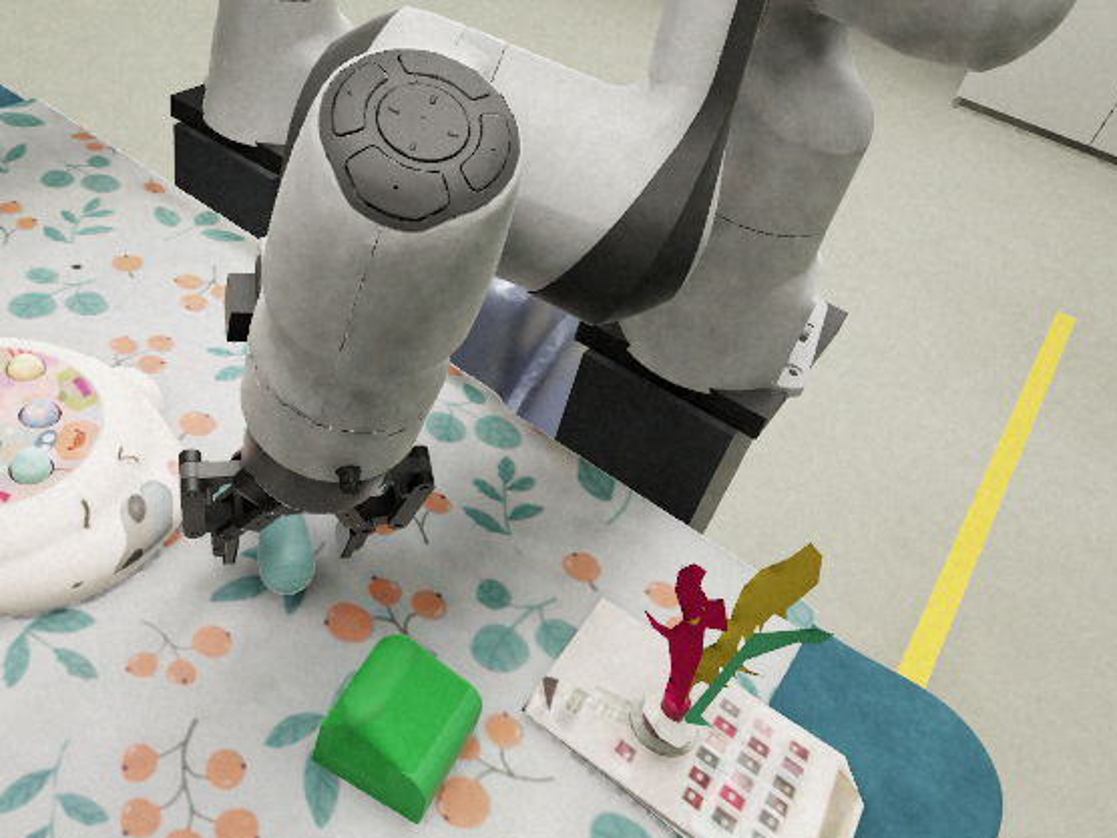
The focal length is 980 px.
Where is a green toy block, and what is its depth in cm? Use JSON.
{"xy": [414, 706], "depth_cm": 49.9}
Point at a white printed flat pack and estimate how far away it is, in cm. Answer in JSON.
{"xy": [732, 786], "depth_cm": 54.2}
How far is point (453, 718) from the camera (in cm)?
51.2
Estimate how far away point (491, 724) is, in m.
0.55
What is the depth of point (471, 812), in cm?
51.4
